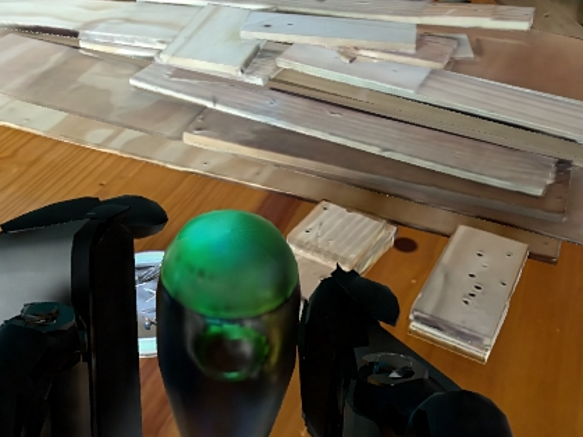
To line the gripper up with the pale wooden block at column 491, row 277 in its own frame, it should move 173 millimetres right and 118 millimetres down.
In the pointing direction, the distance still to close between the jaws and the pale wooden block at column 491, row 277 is 297 millimetres.
